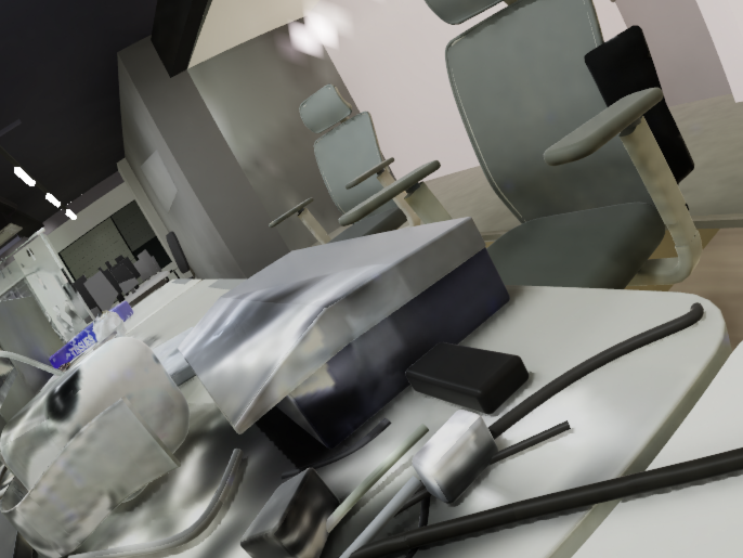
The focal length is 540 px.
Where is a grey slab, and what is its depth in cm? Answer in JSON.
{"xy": [312, 307], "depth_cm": 23.5}
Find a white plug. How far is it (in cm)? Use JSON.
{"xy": [444, 470], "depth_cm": 16.4}
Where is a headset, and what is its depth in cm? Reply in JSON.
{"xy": [127, 426], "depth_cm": 22.8}
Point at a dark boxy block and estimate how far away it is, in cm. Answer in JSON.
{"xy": [298, 498], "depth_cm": 17.4}
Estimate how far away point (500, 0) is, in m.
1.114
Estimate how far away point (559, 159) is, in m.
0.728
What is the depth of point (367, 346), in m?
0.241
